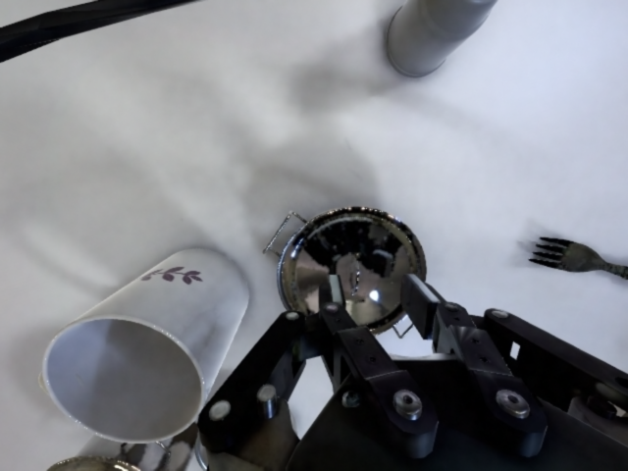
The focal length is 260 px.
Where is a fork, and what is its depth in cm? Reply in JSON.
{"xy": [584, 262], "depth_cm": 21.7}
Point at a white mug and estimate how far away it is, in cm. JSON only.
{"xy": [102, 372], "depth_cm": 15.9}
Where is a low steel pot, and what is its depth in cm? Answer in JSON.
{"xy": [285, 301], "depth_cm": 18.4}
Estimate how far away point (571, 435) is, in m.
0.064
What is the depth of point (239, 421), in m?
0.067
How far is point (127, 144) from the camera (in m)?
0.191
